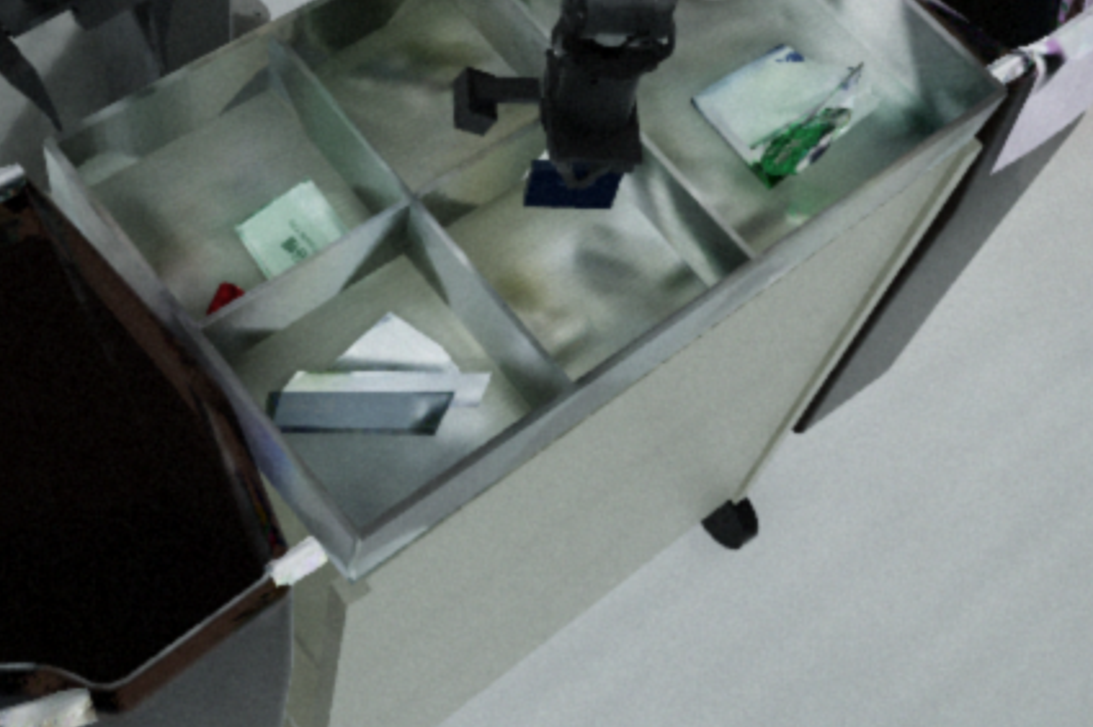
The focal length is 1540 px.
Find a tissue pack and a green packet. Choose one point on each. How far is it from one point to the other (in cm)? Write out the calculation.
Tissue pack: pixel (735, 101), depth ≈ 145.9 cm
Green packet: pixel (821, 135), depth ≈ 139.6 cm
Gap in the image plane ≈ 8.0 cm
Depth gap = 145.9 − 139.6 = 6.3 cm
Total distance = √(gap in the image plane² + depth gap²) = √(8.0² + 6.3²) = 10.2 cm
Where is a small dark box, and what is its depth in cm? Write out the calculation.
Location: (537, 189)
Edge pixels: (526, 181), (615, 192)
Apparent size = √((615 − 526)² + (192 − 181)²) = 90 px
Actual size ≈ 7.5 cm
Distance from the camera = focal length × actual size / apparent size = 1540 × 7.5 / 90 = 128.3 cm
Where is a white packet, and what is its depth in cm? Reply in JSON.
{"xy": [382, 354], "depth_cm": 130.4}
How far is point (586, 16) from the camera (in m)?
1.02
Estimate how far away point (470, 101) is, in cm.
112.2
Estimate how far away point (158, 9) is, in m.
1.11
